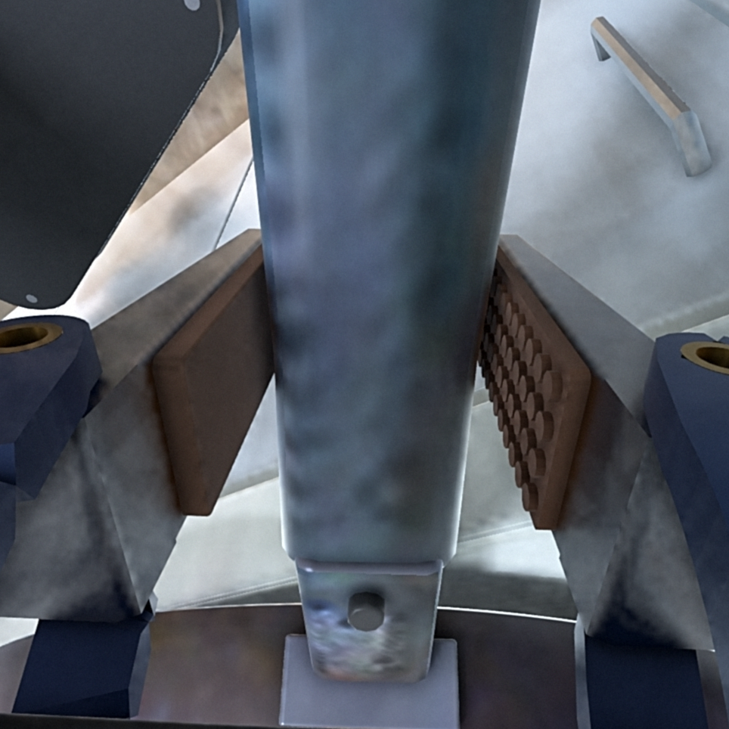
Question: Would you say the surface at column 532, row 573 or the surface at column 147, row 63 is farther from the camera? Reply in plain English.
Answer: The surface at column 147, row 63, I'd say.

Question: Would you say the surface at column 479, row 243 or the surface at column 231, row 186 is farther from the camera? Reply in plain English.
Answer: The surface at column 231, row 186, I'd say.

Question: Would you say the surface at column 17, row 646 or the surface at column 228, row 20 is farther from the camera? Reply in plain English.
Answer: The surface at column 228, row 20, I'd say.

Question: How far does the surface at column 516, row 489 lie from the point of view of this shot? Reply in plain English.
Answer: It's 4.8 inches away.

